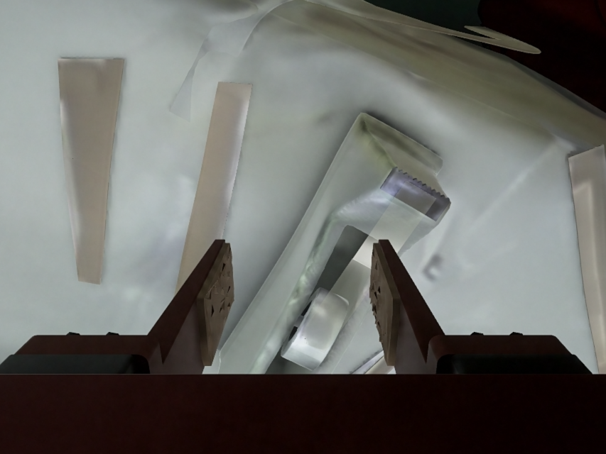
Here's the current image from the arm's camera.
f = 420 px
Estimate the distance from the camera to point (x=98, y=188). A rough figure will do. Say it as you would aloud.
thirty centimetres
How much more distant from the viewpoint is the tan strip at (x=594, y=262) than point (x=213, y=329)? A rough figure will do. Say it as you would aloud.
twenty centimetres
Between point (x=415, y=142) and the tan strip at (x=594, y=262), how far is it? A rough figure will do. Say it as you would aloud.
seventeen centimetres
Is it the case that point (x=577, y=190) lies farther from the camera than point (x=524, y=9)? Return a boolean.
false
